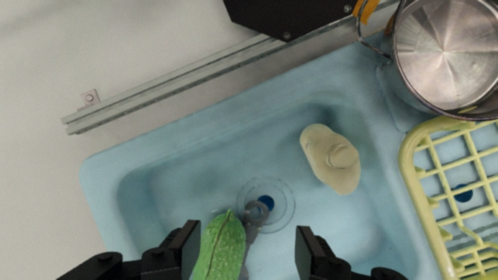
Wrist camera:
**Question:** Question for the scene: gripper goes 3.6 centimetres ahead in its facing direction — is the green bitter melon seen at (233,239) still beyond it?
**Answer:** yes

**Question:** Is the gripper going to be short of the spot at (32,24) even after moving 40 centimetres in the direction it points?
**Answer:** no

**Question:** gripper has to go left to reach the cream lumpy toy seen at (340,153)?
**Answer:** no

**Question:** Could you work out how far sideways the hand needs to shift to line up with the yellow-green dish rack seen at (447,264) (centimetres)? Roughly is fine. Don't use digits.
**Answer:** fourteen centimetres to the right

